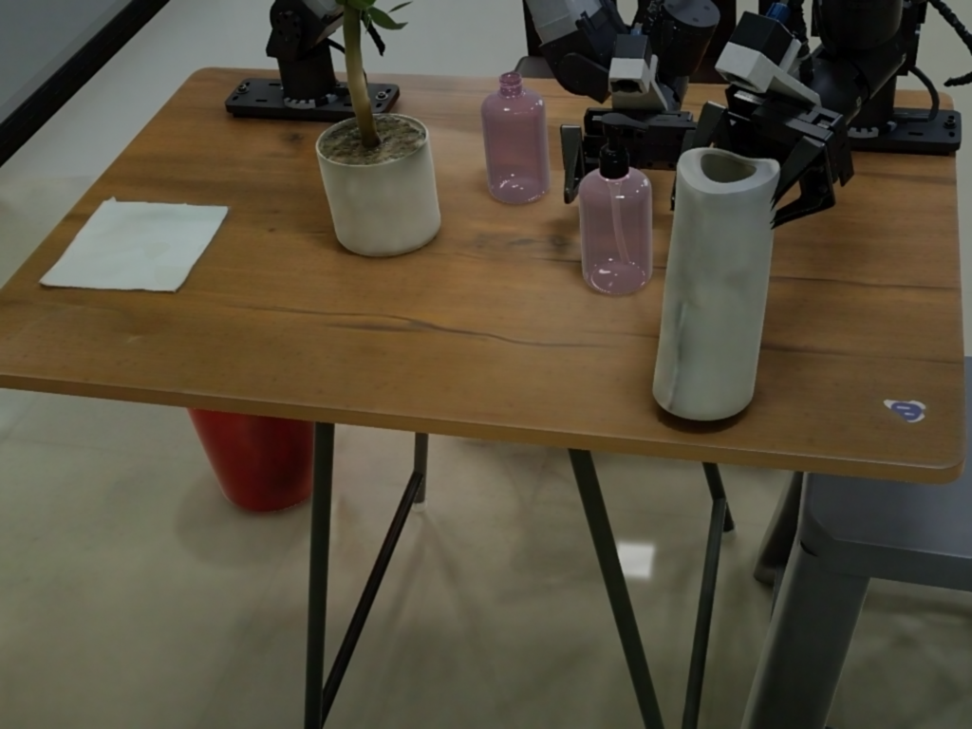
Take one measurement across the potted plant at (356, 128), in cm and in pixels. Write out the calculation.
Real span ≈ 9.4 cm
Endpoints: (322, 133), (419, 120)
Span in the image = √((419 − 322)² + (133 − 120)²) = 98 px
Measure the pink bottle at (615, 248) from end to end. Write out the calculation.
Real span ≈ 10.9 cm
Endpoints: (615, 179), (615, 294)
Span in the image = 294 − 179 = 115 px
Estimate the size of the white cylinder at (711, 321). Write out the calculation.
Real span ≈ 21.2 cm
Endpoints: (701, 420), (730, 151)
Span in the image = √((730 − 701)² + (420 − 151)²) = 271 px
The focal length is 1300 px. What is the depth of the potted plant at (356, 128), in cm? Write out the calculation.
Distance = focal length × real span ÷ span in the image = 1300 × 9.4 ÷ 98 = 124.7 cm
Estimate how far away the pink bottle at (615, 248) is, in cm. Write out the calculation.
Distance = focal length × real span ÷ span in the image = 1300 × 10.9 ÷ 115 = 123.2 cm
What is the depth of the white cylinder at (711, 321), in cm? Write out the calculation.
Distance = focal length × real span ÷ span in the image = 1300 × 21.2 ÷ 271 = 101.7 cm
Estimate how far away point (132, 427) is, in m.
2.243
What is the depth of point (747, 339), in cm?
98.6
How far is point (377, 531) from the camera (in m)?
1.982
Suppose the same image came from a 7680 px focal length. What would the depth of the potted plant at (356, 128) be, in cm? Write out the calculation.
Distance = focal length × real span ÷ span in the image = 7680 × 9.4 ÷ 98 = 736.7 cm
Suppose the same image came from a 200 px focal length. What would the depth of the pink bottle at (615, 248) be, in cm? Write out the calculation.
Distance = focal length × real span ÷ span in the image = 200 × 10.9 ÷ 115 = 19.0 cm
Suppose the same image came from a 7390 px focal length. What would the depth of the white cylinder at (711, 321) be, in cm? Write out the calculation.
Distance = focal length × real span ÷ span in the image = 7390 × 21.2 ÷ 271 = 578.1 cm
